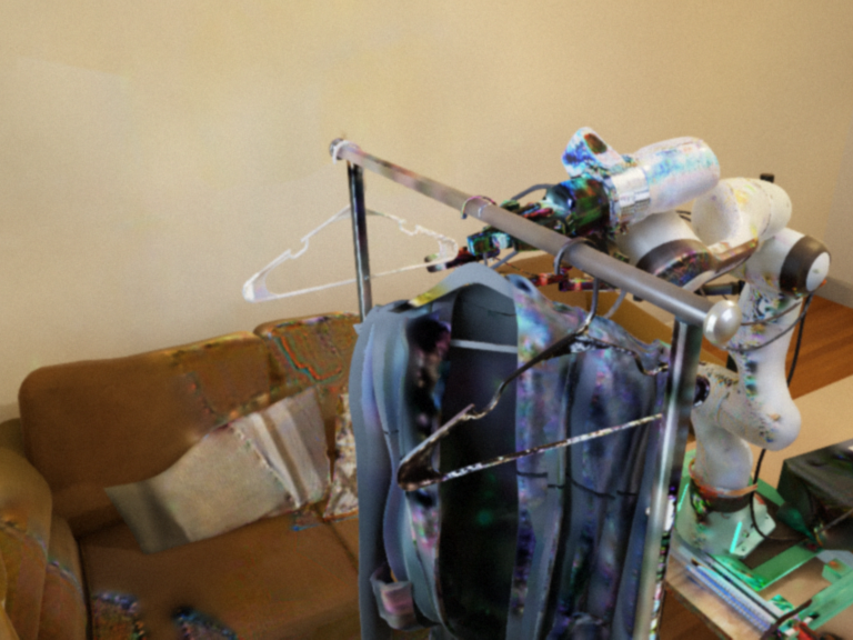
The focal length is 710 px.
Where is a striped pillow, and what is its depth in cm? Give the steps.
Location: (254, 462)
Endpoints: (209, 432), (249, 524)
Span in pixels = √((249 - 209)² + (524 - 432)²) = 100 px
Actual span ≈ 29.1 cm
Distance = focal length × actual span / span in pixels = 710 × 29.1 / 100 = 206.6 cm
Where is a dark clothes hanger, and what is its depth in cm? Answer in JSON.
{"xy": [415, 478], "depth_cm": 70.2}
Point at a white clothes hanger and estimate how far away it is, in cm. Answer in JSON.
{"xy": [256, 286], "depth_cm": 113.2}
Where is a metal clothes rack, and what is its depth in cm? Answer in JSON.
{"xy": [589, 260], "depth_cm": 65.2}
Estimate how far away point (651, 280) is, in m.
0.595
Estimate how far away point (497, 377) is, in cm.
94.2
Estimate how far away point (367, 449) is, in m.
0.982
